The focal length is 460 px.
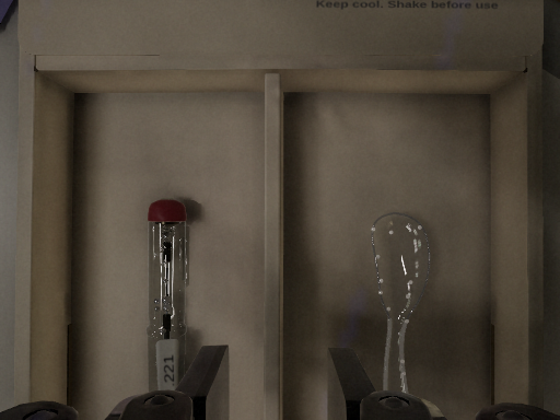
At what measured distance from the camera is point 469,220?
0.188 metres

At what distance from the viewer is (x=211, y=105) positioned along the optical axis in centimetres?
18.8

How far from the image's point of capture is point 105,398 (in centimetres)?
18.6

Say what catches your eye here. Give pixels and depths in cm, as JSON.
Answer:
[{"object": "screwdriver", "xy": [166, 266], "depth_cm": 17.1}, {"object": "clear plastic spoon", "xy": [400, 276], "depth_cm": 18.5}]

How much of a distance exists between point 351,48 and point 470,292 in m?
0.108

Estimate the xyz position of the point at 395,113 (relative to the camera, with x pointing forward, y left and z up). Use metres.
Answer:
(0.189, -0.047, 0.040)

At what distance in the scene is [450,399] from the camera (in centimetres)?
18.7

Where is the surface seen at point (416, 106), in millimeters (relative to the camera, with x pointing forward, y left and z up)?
(189, -56, 42)

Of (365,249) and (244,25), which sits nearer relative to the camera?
(244,25)

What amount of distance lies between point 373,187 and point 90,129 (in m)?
0.118

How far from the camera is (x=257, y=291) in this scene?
0.187 meters

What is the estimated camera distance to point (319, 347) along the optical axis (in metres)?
0.187

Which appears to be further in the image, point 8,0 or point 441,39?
point 8,0

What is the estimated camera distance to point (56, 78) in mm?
170

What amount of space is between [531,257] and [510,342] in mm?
35

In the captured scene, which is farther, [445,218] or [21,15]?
[445,218]

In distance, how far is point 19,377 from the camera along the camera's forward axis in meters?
0.161

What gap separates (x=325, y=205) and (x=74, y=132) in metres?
0.106
